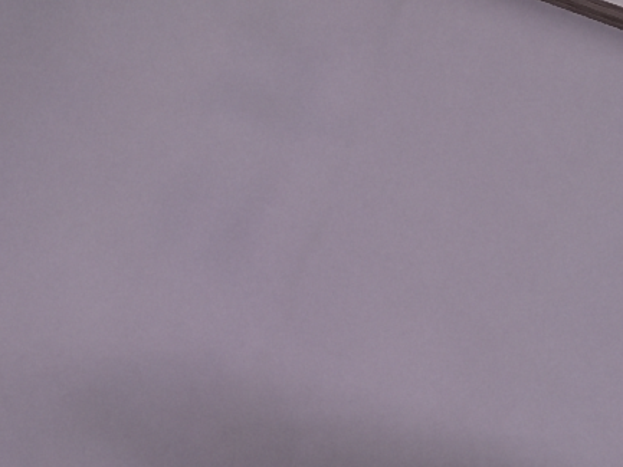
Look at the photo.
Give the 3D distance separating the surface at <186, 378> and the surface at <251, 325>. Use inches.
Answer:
about 0.5 inches
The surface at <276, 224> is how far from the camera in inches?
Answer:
about 6.3 inches
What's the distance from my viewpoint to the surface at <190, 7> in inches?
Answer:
about 7.0 inches
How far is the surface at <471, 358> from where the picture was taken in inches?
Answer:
about 5.8 inches
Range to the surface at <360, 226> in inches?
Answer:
about 6.2 inches
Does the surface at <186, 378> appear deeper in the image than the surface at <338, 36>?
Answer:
no
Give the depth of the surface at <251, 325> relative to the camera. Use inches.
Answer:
about 6.0 inches
